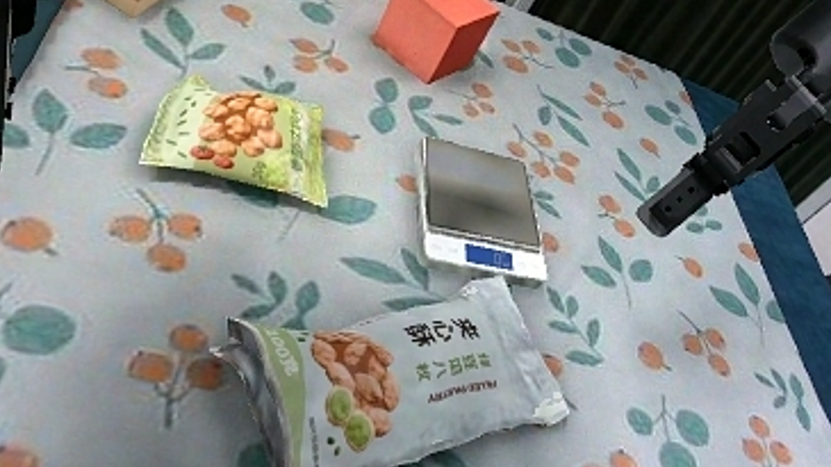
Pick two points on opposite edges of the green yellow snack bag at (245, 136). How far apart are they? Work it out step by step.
Actual size ≈ 10.9 cm
Endpoints: (157, 115), (320, 154)
Apparent size = sqrt((320 - 157)^2 + (154 - 115)^2) = 168 px
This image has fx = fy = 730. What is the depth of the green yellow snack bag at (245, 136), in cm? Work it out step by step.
Distance from the camera = focal length * actual size / apparent size = 730 * 10.9 / 168 = 47.4 cm
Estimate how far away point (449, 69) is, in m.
0.691
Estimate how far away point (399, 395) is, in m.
0.410
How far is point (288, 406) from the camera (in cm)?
37.2
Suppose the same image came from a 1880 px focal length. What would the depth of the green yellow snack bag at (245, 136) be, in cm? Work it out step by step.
Distance from the camera = focal length * actual size / apparent size = 1880 * 10.9 / 168 = 122.0 cm
